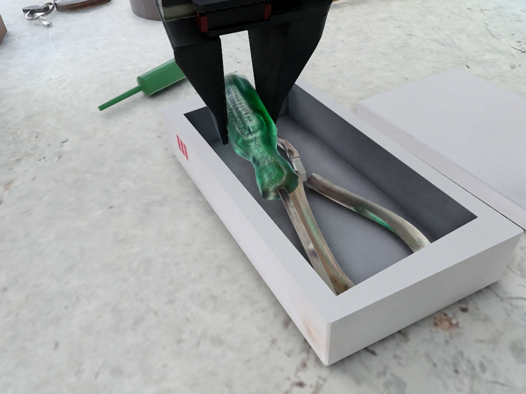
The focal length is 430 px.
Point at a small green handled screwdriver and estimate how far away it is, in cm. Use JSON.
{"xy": [248, 115], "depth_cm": 23.2}
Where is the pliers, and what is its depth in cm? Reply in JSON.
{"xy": [390, 218], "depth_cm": 22.0}
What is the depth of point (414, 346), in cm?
18.5
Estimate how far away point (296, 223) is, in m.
0.204
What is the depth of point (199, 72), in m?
0.198
